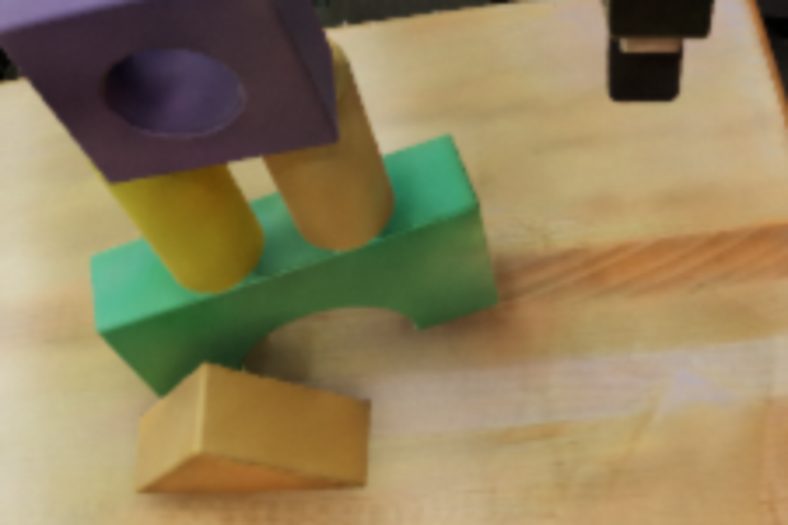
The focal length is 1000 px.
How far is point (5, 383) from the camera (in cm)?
45.6
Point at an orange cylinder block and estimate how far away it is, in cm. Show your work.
Pixel: (334, 197)
Edges: (266, 170), (374, 133)
Span in pixels = √((374 − 266)² + (170 − 133)²) = 114 px
Physical span ≈ 3.8 cm
Distance from the camera = focal length × physical span ÷ span in pixels = 1000 × 3.8 ÷ 114 = 33.3 cm
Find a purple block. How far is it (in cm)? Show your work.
Pixel: (211, 47)
Edges: (25, 73), (311, 6)
Span in pixels = √((311 − 25)² + (73 − 6)²) = 294 px
Physical span ≈ 8.1 cm
Distance from the camera = focal length × physical span ÷ span in pixels = 1000 × 8.1 ÷ 294 = 27.6 cm
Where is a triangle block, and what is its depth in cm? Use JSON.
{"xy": [232, 456], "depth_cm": 35.9}
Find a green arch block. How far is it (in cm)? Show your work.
Pixel: (190, 330)
Edges: (105, 341), (482, 216)
Span in pixels = √((482 − 105)² + (341 − 216)²) = 397 px
Physical span ≈ 15.0 cm
Distance from the camera = focal length × physical span ÷ span in pixels = 1000 × 15.0 ÷ 397 = 37.8 cm
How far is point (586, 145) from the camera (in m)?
0.45
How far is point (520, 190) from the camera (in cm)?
44.4
